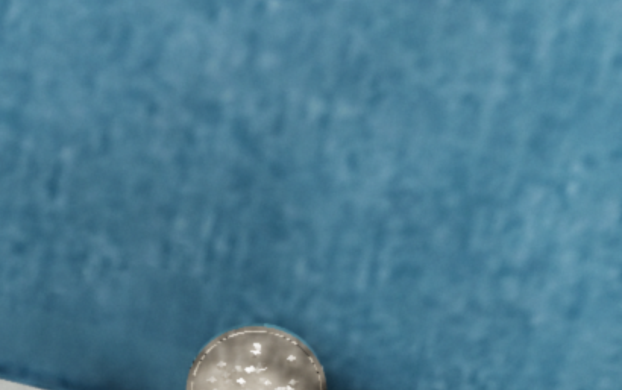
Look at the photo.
The spot at (32, 381) has a depth from the camera of 20.2 centimetres.
distance from the spot at (254, 327) to the spot at (304, 119) is roughly 3.8 centimetres
The 3D distance between the spot at (458, 170) and the spot at (116, 339) comes to 6.9 centimetres.
The distance from the camera to the spot at (116, 339) is 20.0 centimetres.
The z-distance from the camera to the spot at (304, 119) is 19.2 centimetres.
Measured from the camera, the spot at (472, 49) is 19.0 centimetres away.
